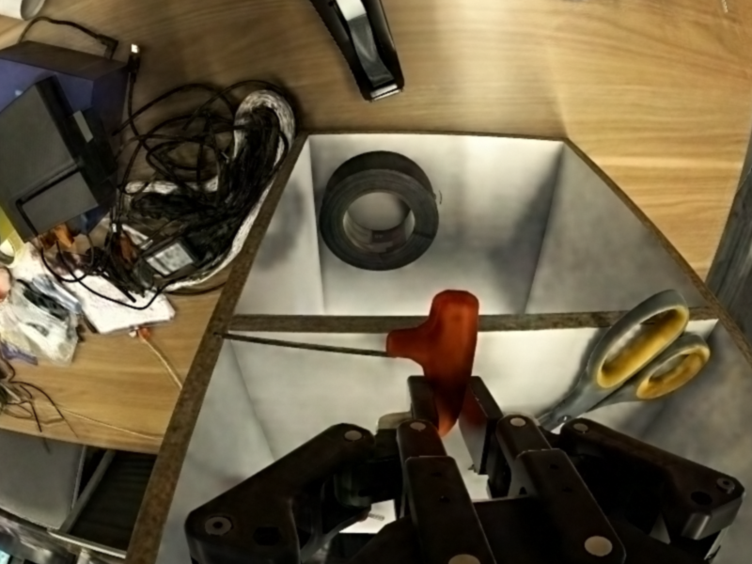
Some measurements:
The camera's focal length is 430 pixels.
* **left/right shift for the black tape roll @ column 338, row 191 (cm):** 6.0 left
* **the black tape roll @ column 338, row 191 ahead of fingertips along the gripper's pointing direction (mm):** 290
